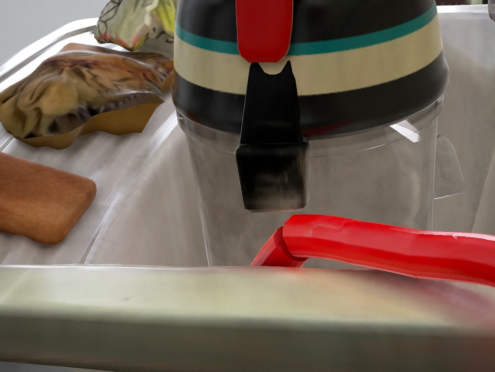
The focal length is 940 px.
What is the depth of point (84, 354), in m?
0.432
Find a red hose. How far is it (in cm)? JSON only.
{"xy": [333, 232], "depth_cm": 43.1}
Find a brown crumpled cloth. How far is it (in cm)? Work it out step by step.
Location: (87, 84)
Endpoints: (3, 89), (159, 105)
Size in pixels = √((159 - 3)² + (105 - 89)²) = 157 px
Real size ≈ 12.3 cm
Depth = focal length × real size / size in pixels = 940 × 12.3 / 157 = 73.6 cm
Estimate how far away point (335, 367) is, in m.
0.406
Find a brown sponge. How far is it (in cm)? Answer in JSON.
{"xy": [36, 203], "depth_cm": 59.3}
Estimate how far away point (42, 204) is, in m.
0.594
